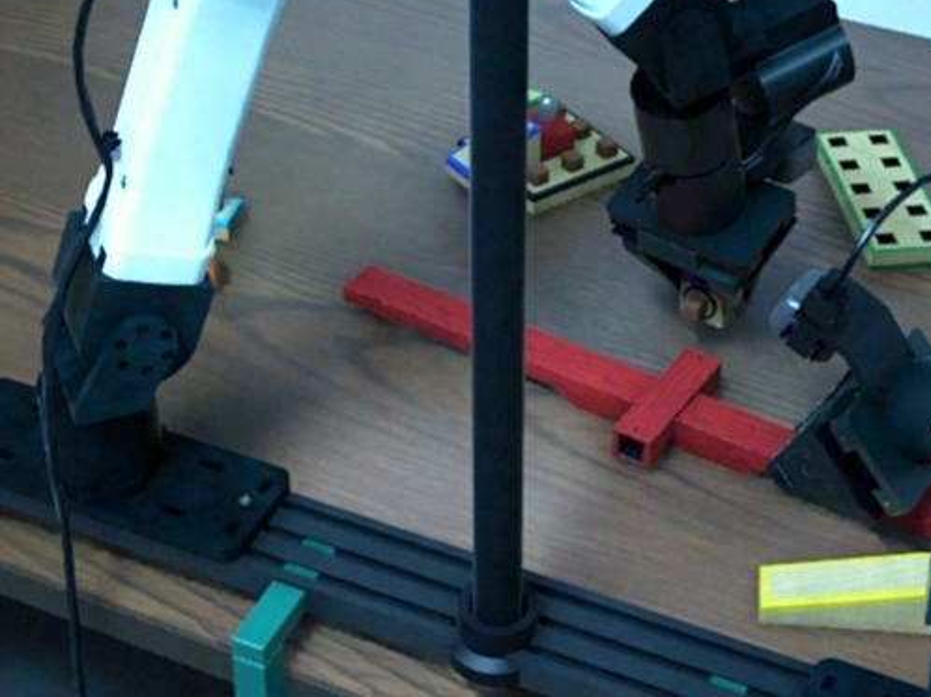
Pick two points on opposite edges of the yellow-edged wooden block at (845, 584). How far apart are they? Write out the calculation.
Actual size ≈ 3.8 cm
Opposite edges: (845, 558), (845, 627)
Apparent size = 627 - 558 = 69 px
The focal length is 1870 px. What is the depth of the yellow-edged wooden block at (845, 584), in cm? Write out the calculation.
Depth = focal length · actual size / apparent size = 1870 · 3.8 / 69 = 103.0 cm
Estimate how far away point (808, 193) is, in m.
1.379
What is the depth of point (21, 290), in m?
1.251
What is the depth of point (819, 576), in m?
1.029
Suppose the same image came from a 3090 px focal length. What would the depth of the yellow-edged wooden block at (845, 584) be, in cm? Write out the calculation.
Depth = focal length · actual size / apparent size = 3090 · 3.8 / 69 = 170.2 cm
